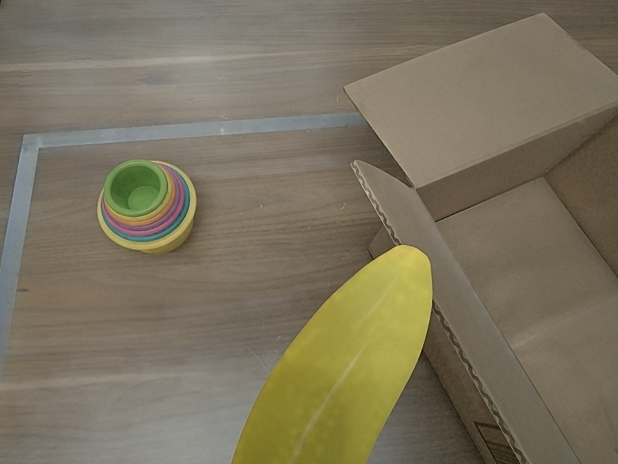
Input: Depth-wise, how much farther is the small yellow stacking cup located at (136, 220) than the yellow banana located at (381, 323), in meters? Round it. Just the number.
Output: 0.20
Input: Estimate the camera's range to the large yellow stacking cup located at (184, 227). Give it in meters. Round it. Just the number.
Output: 0.36
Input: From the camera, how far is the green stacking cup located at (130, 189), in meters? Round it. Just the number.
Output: 0.36
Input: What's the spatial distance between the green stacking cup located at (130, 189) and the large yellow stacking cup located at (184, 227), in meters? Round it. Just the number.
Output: 0.06
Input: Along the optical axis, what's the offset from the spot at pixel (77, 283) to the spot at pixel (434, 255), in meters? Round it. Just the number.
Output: -0.16
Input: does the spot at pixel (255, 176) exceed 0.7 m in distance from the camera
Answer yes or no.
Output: No
